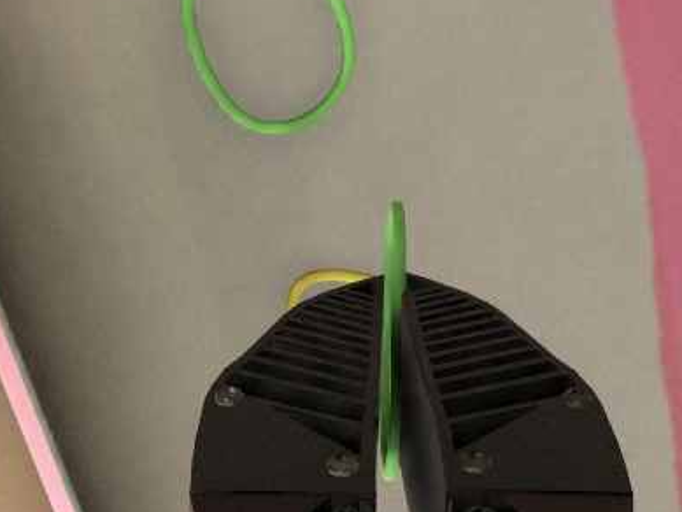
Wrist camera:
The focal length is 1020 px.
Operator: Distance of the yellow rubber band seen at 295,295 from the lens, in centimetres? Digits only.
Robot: 25.0
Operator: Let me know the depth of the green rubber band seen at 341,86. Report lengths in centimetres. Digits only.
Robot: 24.1
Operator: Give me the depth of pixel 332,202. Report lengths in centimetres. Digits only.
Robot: 25.0
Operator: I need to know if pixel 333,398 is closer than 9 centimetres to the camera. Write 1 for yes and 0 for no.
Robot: 0
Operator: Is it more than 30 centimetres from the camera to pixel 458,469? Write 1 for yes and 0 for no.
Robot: 0
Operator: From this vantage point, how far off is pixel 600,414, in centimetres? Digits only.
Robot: 13.5
